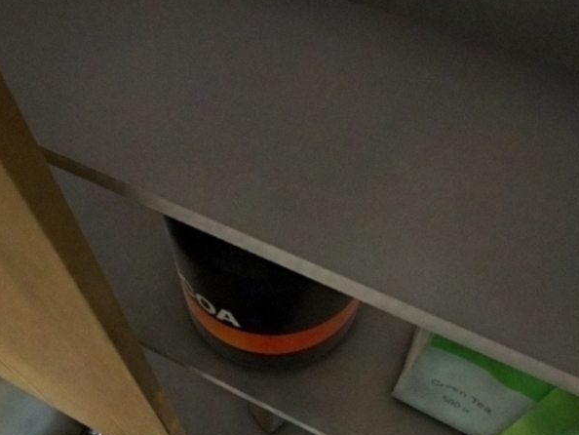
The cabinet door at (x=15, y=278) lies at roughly 37.0 cm from the camera.
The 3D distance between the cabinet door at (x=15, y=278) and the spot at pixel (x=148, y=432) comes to 34.5 cm.
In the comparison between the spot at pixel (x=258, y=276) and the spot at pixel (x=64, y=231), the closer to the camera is the spot at pixel (x=64, y=231).
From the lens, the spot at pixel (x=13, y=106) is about 22.1 cm away.
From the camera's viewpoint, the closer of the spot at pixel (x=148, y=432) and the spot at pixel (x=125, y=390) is the spot at pixel (x=125, y=390).
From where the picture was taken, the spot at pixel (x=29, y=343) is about 55.1 cm away.
